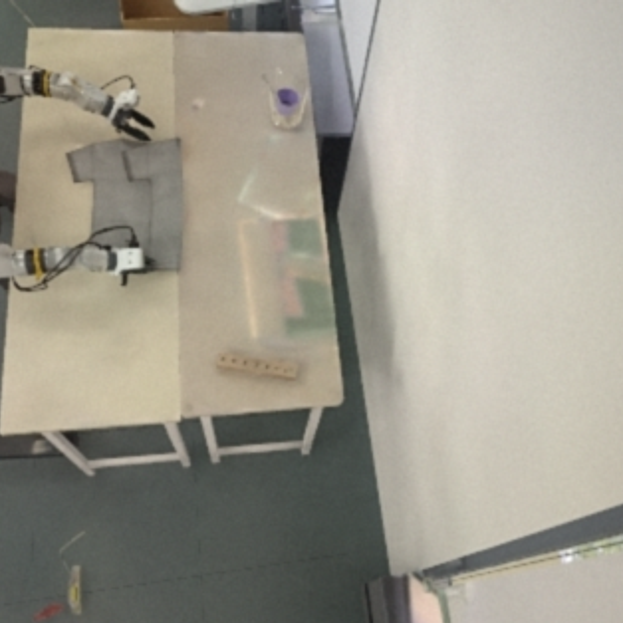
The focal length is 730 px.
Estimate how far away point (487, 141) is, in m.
1.239
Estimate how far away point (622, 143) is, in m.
0.828
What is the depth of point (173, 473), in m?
2.423
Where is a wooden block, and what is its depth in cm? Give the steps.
Position in the image: (280, 372)
Edge pixels: (216, 360), (295, 373)
Apparent size = sqrt((295 - 216)**2 + (373 - 360)**2) = 80 px
Physical size ~ 19.2 cm
Depth = focal length * physical size / apparent size = 730 * 19.2 / 80 = 175.2 cm
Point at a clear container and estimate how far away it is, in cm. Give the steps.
Position in the image: (282, 118)
Edge pixels: (283, 73), (295, 126)
Apparent size = sqrt((295 - 283)**2 + (126 - 73)**2) = 54 px
Physical size ~ 14.6 cm
Depth = focal length * physical size / apparent size = 730 * 14.6 / 54 = 197.4 cm
